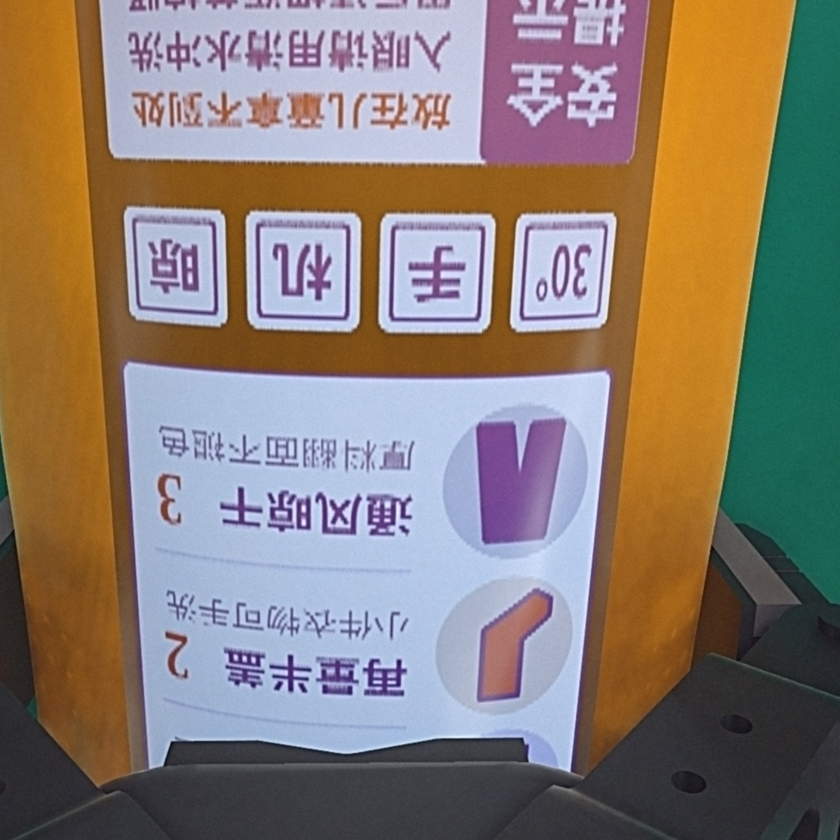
The remaining forward travel before the fingers are even with the spot at pixel column 768, row 474 is 1 centimeter.
The spot at pixel column 805, row 234 lies roughly 8 centimeters from the fingertips.
From the hand's current position, the spot at pixel column 768, row 474 is to the right.
